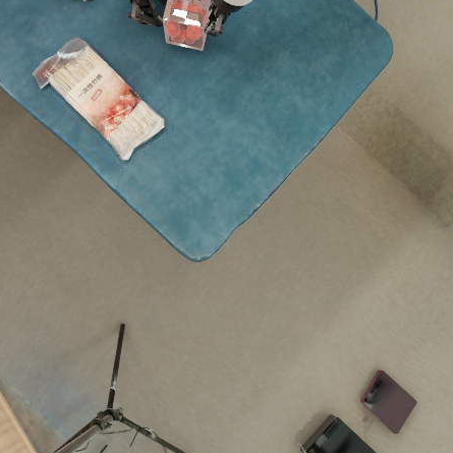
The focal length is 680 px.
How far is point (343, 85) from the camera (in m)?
1.56
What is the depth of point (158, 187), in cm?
147.1
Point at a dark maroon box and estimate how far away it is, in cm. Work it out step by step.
Location: (395, 397)
Edge pixels: (369, 384), (407, 418)
Apparent span = sqrt((407 - 369)^2 + (418 - 384)^2) = 51 px
Real span ≈ 15.7 cm
Distance from the camera = focal length * real span / apparent span = 680 * 15.7 / 51 = 209.3 cm
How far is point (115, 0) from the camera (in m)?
1.53
